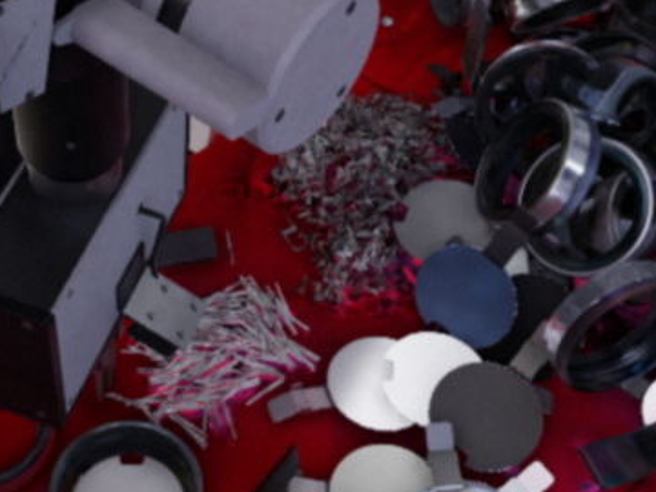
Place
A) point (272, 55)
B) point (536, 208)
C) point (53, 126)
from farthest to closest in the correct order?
1. point (536, 208)
2. point (53, 126)
3. point (272, 55)

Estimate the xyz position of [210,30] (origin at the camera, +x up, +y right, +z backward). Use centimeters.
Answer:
(5.8, -3.2, -32.6)

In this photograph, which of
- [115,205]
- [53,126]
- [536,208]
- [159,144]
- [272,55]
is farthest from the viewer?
[536,208]

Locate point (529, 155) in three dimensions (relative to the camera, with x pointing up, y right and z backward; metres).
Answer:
(0.051, 0.113, -0.700)

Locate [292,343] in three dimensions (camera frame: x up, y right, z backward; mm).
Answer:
(-52, -19, -644)

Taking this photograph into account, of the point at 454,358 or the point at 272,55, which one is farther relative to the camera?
the point at 454,358

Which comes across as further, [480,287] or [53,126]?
[480,287]

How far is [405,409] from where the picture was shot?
0.618 meters

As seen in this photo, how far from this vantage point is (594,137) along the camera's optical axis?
0.620m

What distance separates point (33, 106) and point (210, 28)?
0.384 ft

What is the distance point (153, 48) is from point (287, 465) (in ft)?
0.975

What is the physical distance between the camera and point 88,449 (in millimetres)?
587

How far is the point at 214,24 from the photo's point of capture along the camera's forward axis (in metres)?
0.325

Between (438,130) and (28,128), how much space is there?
13.77 inches

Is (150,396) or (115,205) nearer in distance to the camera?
(115,205)

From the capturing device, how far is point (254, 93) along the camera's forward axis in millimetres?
319

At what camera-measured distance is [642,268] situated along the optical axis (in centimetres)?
59.2

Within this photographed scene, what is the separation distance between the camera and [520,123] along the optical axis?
0.655 metres

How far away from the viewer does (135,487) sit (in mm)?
585

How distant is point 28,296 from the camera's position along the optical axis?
0.438 metres

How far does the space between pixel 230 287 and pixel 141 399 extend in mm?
85

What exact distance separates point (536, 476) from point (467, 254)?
0.117 m

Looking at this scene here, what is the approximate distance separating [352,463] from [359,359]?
2.42 inches
